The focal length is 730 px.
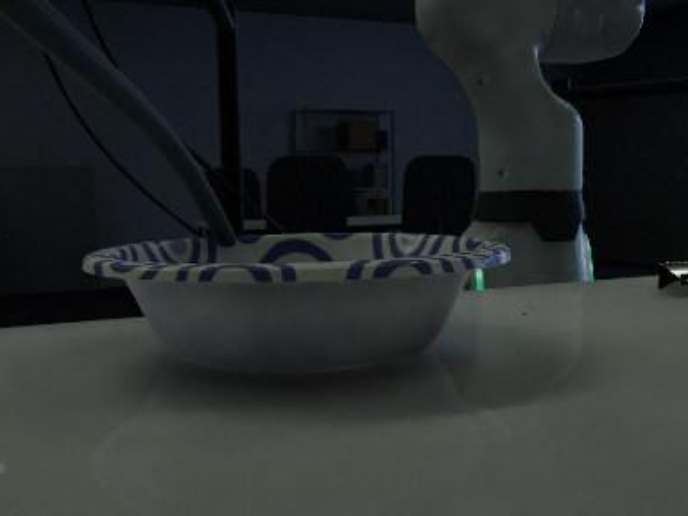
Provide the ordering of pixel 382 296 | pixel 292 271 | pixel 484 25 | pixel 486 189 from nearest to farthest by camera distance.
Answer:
pixel 292 271
pixel 382 296
pixel 484 25
pixel 486 189

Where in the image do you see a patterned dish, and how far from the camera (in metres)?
(228, 325), 0.216 metres

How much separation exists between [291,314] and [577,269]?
623mm

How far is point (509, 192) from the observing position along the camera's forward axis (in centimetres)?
76.7

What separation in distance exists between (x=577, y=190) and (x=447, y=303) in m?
0.585

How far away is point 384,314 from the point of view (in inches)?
8.63

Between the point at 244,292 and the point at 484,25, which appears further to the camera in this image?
the point at 484,25

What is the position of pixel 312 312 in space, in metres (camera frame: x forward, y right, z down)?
(0.211, -0.009, 0.016)

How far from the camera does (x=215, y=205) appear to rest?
29.4 cm

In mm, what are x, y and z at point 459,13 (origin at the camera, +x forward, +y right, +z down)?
(722, 114, -242)

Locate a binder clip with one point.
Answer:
(678, 276)

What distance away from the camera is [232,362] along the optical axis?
22.4 cm

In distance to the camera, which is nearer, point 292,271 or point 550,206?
point 292,271

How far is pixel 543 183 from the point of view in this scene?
2.470 feet

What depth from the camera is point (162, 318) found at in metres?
0.231

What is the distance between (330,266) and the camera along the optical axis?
196mm

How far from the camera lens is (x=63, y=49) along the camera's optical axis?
0.165 meters

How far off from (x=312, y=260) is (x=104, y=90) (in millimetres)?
152

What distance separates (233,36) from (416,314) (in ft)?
2.682
